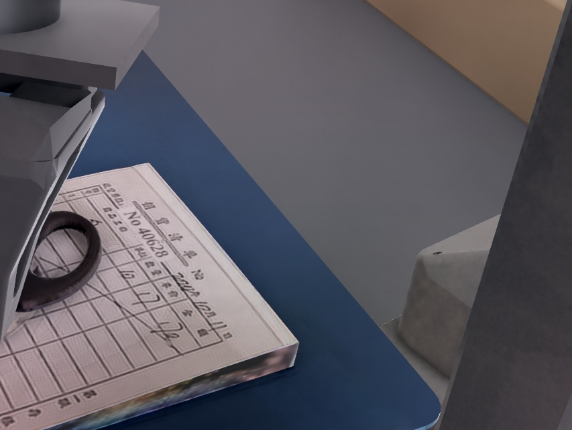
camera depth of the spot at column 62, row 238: 380 millimeters
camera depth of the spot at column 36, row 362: 326 millimeters
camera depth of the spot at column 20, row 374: 321 millimeters
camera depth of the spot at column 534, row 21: 2155 millimeters
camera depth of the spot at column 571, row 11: 702 millimeters
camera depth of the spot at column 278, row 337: 348 millimeters
